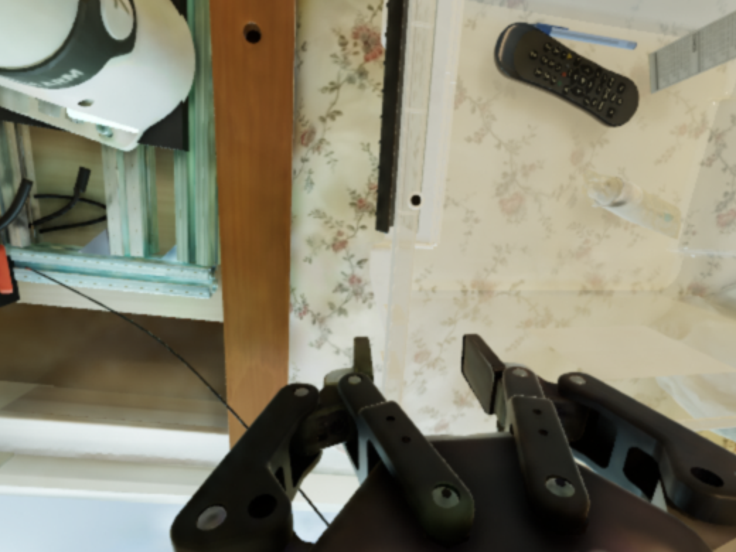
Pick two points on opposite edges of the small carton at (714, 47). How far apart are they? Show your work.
Actual size ~ 4.6 cm
Endpoints: (703, 25), (722, 63)
Apparent size = sqrt((722 - 703)**2 + (63 - 25)**2) = 42 px
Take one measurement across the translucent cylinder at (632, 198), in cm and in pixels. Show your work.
Actual size ~ 4.2 cm
Endpoints: (624, 219), (637, 187)
Apparent size = sqrt((637 - 624)**2 + (219 - 187)**2) = 35 px
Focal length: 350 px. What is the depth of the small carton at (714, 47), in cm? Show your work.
Depth = focal length * actual size / apparent size = 350 * 4.6 / 42 = 38.3 cm
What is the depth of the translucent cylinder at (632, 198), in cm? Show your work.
Depth = focal length * actual size / apparent size = 350 * 4.2 / 35 = 42.0 cm
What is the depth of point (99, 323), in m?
1.125
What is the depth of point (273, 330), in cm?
36.3
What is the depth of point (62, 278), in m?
0.418
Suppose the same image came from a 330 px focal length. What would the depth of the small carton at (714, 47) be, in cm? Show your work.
Depth = focal length * actual size / apparent size = 330 * 4.6 / 42 = 36.1 cm
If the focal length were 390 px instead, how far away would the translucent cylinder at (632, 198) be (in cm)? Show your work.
Depth = focal length * actual size / apparent size = 390 * 4.2 / 35 = 46.8 cm
